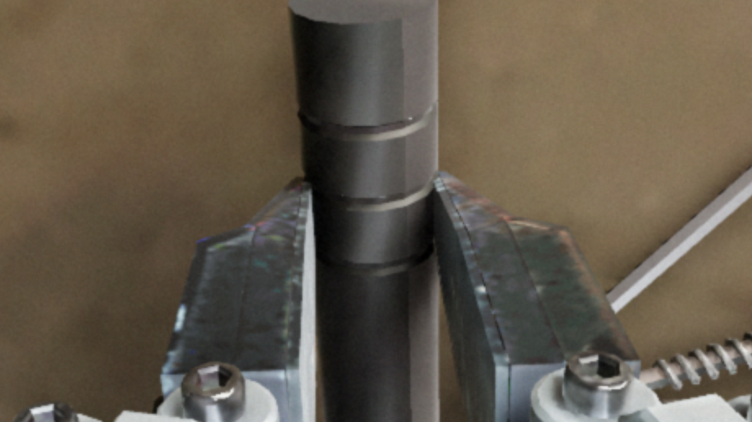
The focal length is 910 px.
The silver hex key is positioned to the gripper's right.
Only counting the approach direction, the silver hex key is forward of the fingertip plane by 1 inch.
